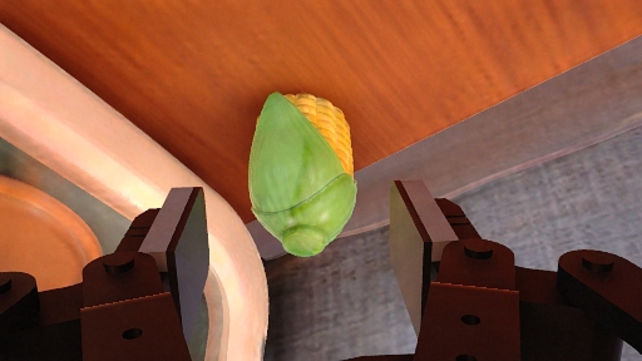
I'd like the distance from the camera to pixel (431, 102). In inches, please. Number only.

8.8

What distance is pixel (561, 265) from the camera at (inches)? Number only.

4.3

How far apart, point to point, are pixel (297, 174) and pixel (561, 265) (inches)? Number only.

4.0

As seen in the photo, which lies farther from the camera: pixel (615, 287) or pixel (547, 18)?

pixel (547, 18)

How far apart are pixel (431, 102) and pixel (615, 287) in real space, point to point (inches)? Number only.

5.1

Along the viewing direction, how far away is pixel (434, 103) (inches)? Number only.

8.8

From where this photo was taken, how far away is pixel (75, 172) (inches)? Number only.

8.0

